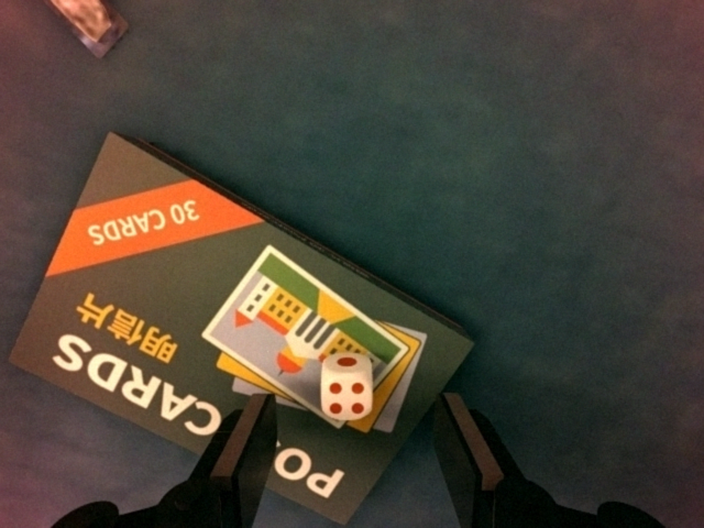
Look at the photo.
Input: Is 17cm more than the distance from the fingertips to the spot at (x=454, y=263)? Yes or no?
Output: Yes.
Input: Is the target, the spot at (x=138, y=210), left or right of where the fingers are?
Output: left
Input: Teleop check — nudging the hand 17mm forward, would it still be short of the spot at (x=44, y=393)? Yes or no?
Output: Yes.
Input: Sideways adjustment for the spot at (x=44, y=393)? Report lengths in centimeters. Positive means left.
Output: 13.4
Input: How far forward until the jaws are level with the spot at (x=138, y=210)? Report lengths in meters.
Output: 0.016
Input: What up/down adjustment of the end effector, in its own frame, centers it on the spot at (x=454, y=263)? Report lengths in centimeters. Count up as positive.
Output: 4.8
